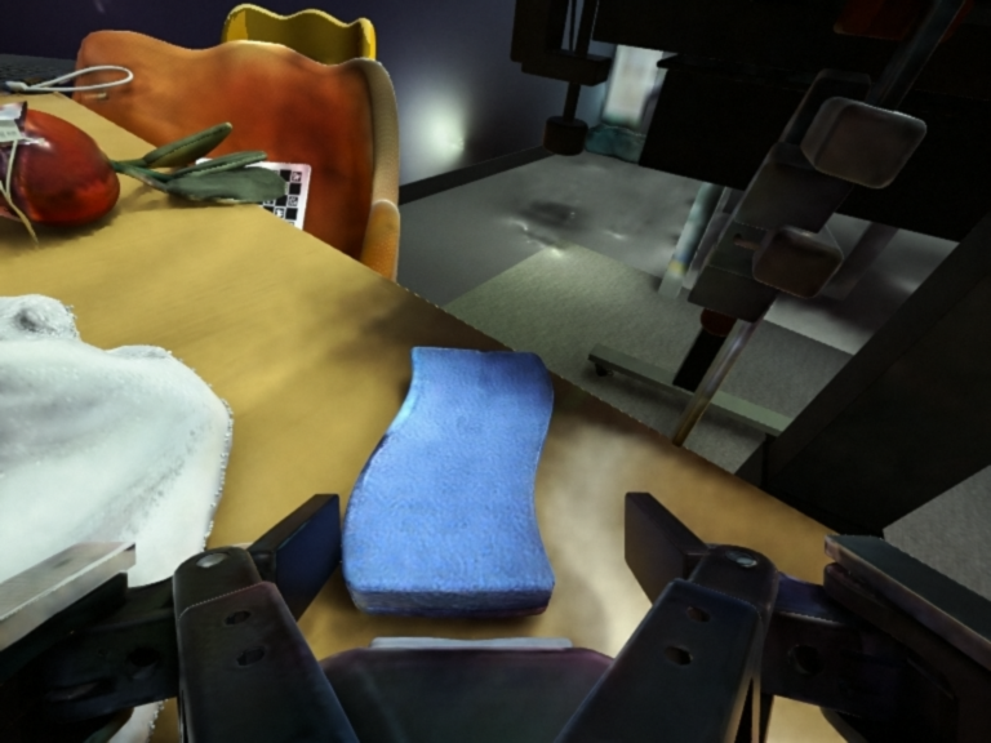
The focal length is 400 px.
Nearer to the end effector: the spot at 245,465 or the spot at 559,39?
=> It would be the spot at 245,465.
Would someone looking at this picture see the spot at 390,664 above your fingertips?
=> No.
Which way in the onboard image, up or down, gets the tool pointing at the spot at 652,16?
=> Up, in its own frame.
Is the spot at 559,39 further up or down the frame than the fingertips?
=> In the frame, the spot at 559,39 appears further up.
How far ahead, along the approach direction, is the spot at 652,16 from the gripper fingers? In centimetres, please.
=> Approximately 6 cm.
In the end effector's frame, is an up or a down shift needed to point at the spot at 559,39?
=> Shift up.
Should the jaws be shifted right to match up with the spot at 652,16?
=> Yes.
